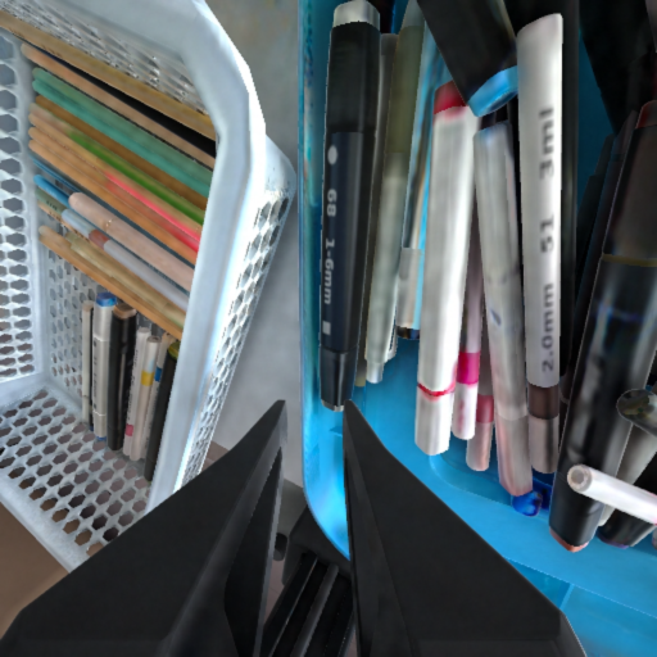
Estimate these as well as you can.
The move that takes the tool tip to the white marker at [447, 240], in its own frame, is 4.3 centimeters right, 5.4 centimeters up and 2.2 centimeters forward.
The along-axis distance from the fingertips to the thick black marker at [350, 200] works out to 4.2 centimeters.
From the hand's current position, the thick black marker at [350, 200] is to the right.
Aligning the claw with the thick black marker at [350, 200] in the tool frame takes 1.3 centimeters right and 6.3 centimeters up.
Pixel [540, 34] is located 11.5 centimeters from the end effector's fingertips.
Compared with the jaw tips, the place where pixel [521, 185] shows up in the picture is higher.
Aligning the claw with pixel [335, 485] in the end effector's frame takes 0.9 centimeters right and 10.0 centimeters down.
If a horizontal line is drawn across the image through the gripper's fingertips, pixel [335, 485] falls below it.
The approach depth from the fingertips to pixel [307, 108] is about 6.3 centimeters.
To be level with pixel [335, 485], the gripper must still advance 4.4 centimeters.
